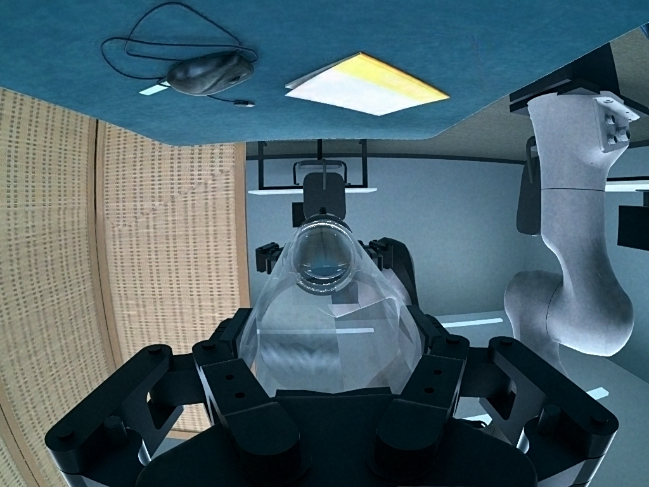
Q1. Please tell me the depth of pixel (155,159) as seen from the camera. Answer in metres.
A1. 0.878

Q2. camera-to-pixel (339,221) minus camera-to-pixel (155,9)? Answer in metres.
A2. 0.260

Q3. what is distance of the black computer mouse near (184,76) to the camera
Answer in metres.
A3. 0.321

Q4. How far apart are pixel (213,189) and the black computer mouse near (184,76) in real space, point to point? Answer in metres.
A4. 0.597

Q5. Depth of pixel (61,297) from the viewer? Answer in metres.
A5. 0.719

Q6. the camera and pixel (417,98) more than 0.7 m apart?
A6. no

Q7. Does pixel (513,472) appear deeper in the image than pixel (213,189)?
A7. no

